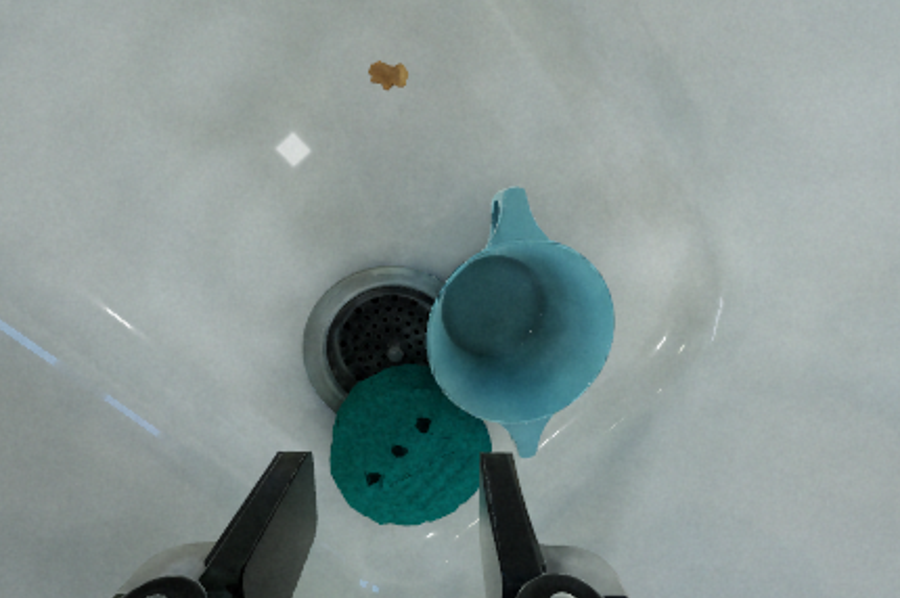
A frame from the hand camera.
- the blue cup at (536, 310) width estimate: 101 millimetres
